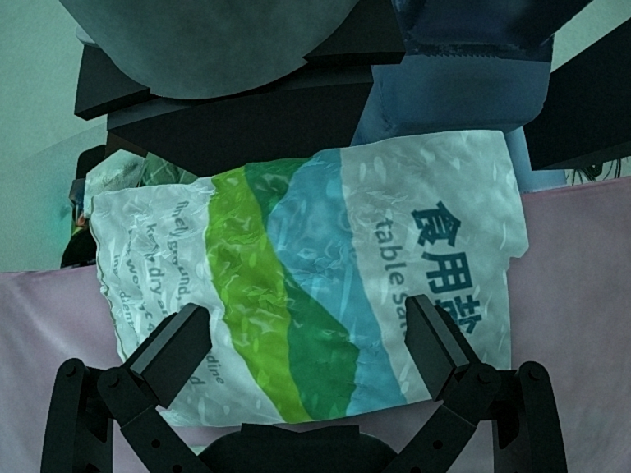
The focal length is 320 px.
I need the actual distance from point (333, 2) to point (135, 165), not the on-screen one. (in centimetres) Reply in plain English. The segment joining point (333, 2) and point (135, 165) has a length of 54.2 centimetres.
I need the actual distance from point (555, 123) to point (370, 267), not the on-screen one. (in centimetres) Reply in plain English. The segment joining point (555, 123) and point (370, 267) has a length of 48.1 centimetres.
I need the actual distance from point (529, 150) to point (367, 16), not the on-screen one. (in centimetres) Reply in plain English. The segment joining point (529, 150) and point (367, 16) has a length of 49.4 centimetres.
